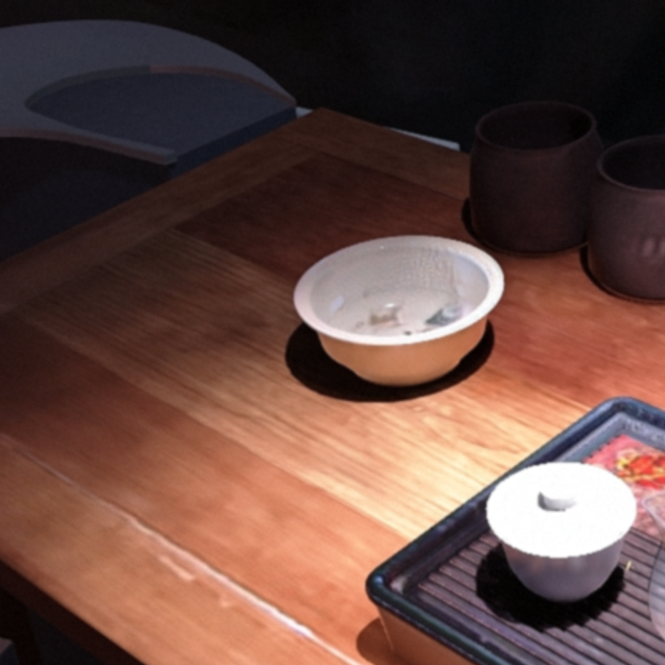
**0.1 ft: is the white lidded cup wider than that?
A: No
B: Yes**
B

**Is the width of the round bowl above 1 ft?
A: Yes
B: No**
B

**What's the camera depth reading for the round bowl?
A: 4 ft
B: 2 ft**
A

